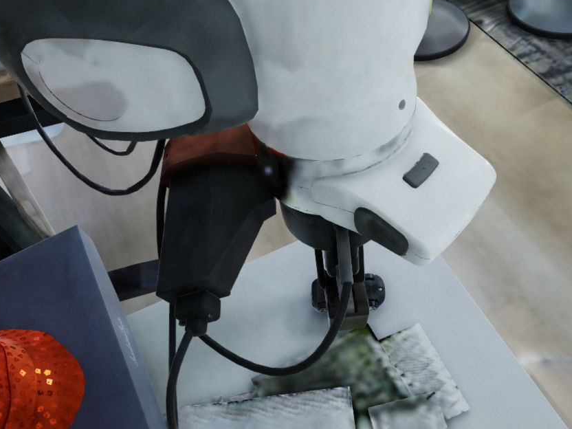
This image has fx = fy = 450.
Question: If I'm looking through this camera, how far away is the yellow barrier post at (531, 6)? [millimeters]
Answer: Roughly 1541 millimeters

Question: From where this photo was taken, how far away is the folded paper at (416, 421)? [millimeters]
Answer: Roughly 363 millimeters

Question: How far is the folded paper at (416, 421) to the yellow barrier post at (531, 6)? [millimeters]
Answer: Roughly 1634 millimeters

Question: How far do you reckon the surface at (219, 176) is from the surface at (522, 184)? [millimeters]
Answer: Roughly 1150 millimeters

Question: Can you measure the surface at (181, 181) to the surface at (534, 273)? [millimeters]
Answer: Roughly 1026 millimeters

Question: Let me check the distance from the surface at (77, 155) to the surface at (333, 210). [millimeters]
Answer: Roughly 1469 millimeters

